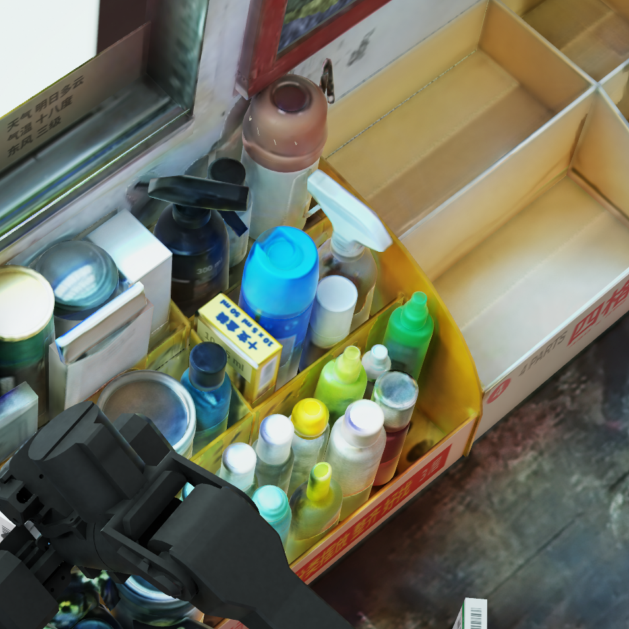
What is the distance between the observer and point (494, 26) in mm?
2002

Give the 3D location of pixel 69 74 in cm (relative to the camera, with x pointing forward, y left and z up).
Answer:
(156.9, 19.6, 19.2)

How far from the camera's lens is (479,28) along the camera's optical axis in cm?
201.5

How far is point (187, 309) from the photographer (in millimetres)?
1751

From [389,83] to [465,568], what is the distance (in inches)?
19.04

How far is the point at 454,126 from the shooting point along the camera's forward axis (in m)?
1.993

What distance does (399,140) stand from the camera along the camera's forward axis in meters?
1.978

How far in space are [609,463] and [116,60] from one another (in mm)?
656

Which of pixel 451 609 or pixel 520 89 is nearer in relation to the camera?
pixel 451 609

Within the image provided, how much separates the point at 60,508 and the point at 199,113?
0.428 metres

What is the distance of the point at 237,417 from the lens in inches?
69.29

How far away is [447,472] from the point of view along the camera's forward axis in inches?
74.96

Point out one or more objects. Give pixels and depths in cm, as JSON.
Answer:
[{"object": "white box", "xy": [72, 368], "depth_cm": 161.0}]

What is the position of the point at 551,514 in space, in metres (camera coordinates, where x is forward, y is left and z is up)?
(1.891, -0.229, -0.193)

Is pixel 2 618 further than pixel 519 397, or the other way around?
pixel 519 397

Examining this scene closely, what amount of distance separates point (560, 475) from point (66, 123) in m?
0.616

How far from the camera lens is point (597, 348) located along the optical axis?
1992 mm

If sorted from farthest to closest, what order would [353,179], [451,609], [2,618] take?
[353,179] > [451,609] > [2,618]
